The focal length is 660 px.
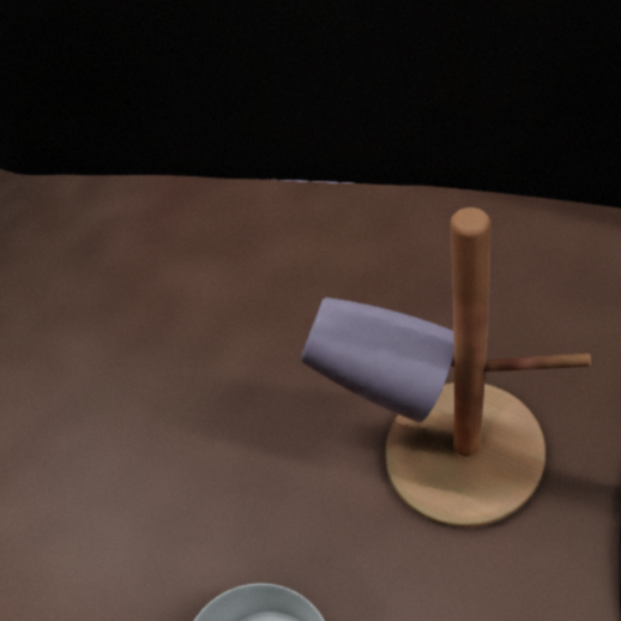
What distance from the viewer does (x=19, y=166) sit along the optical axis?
103.8 cm

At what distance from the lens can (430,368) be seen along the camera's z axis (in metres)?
0.477

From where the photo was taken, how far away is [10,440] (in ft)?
2.241

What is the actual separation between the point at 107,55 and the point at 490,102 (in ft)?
1.599

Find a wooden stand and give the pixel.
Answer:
[488,451]

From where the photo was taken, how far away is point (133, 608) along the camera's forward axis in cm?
53.5

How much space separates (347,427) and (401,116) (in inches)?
14.79

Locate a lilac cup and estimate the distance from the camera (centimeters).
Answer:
(335, 348), 48.5 centimeters

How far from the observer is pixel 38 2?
0.756m

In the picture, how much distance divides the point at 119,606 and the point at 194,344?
299 millimetres

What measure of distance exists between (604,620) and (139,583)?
1.335 feet

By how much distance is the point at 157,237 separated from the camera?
861 mm

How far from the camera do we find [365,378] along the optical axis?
486 millimetres

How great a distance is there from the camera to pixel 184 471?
2.039ft

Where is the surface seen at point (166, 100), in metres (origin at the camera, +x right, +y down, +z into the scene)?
(-0.191, -0.284, 0.844)

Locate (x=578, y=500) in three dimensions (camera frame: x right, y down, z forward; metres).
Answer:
(0.237, 0.163, 0.531)
